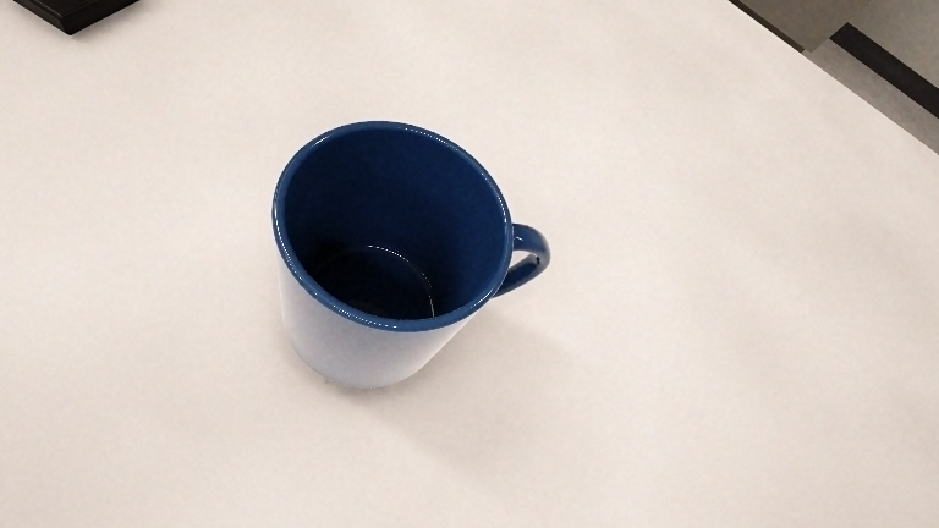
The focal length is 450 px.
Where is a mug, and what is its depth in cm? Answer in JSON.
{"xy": [400, 264], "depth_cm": 23.8}
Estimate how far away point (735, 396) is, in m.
0.280
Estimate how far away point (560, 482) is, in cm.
22.2
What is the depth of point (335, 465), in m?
0.194
